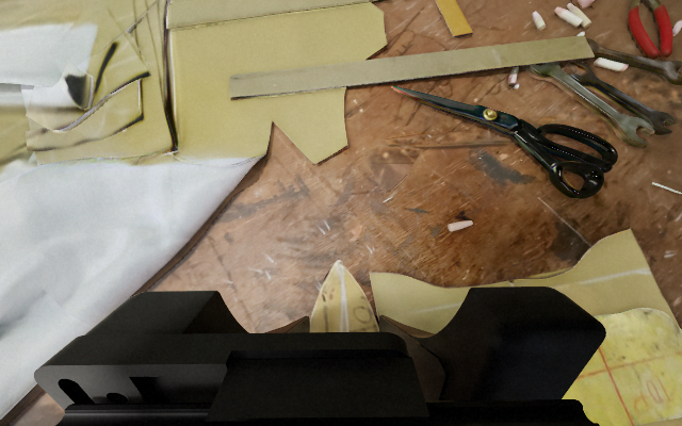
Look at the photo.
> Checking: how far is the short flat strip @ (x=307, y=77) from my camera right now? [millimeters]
Roughly 281 millimeters
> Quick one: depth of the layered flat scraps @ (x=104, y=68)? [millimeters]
Roughly 278 millimeters
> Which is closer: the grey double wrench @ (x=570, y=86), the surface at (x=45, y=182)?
The surface at (x=45, y=182)
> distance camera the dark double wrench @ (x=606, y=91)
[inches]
Roughly 10.5 inches
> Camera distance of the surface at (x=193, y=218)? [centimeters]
Roughly 22.4 centimeters
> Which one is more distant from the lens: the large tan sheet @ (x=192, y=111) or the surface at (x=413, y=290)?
The large tan sheet @ (x=192, y=111)
